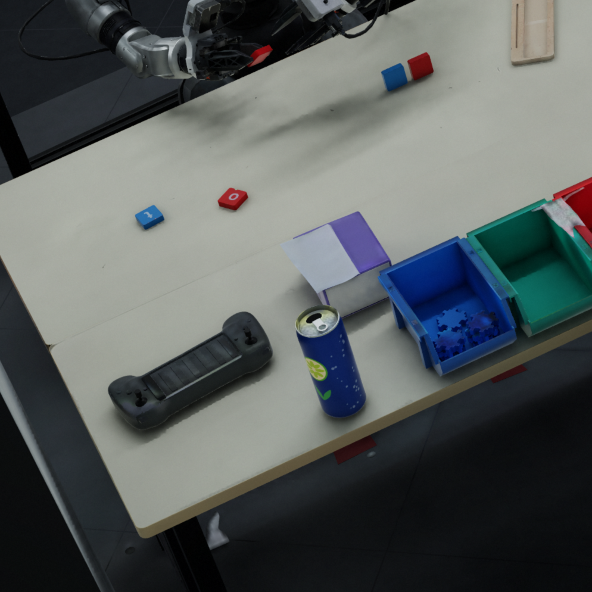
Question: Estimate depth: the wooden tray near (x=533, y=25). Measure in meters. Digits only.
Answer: 3.38

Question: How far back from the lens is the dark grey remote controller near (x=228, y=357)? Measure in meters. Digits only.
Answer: 2.95

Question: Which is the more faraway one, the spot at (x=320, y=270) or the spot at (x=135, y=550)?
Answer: spot at (x=135, y=550)

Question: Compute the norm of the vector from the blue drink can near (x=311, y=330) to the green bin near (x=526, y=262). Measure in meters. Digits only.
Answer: 0.36

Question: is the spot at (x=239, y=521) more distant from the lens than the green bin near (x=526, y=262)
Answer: Yes

